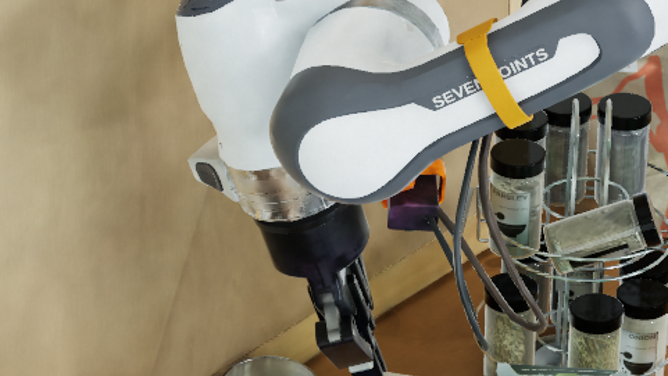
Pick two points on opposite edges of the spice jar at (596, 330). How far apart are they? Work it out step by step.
True span: about 4.2 cm
Endpoints: (569, 329), (620, 332)
Span in the image = sqrt((620 - 569)^2 + (332 - 329)^2) = 51 px
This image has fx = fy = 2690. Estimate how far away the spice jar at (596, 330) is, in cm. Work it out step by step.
Distance from the camera = focal length * true span / span in the image = 2690 * 4.2 / 51 = 221.5 cm
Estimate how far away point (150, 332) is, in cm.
216.7
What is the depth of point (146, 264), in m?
2.135
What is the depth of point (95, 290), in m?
2.100
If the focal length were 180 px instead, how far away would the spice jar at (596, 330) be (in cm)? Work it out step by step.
Distance from the camera = focal length * true span / span in the image = 180 * 4.2 / 51 = 14.8 cm
